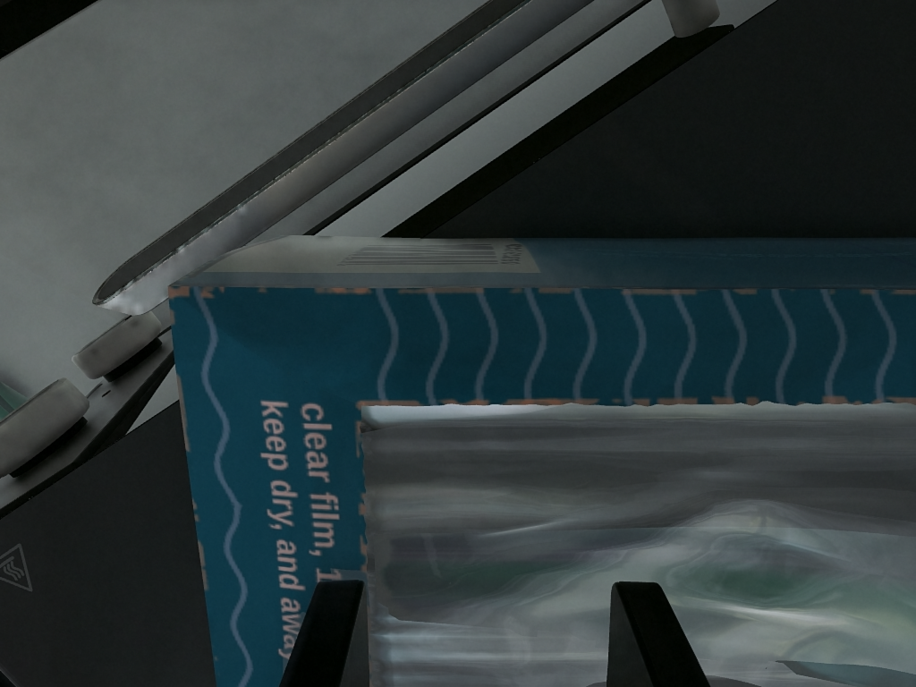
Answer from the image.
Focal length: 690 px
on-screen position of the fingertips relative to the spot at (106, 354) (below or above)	below
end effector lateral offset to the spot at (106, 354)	16.4 cm left
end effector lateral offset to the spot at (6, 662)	14.8 cm left
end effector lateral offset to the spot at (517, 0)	1.0 cm right
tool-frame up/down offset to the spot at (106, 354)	1.5 cm down
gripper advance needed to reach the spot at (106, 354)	21.1 cm
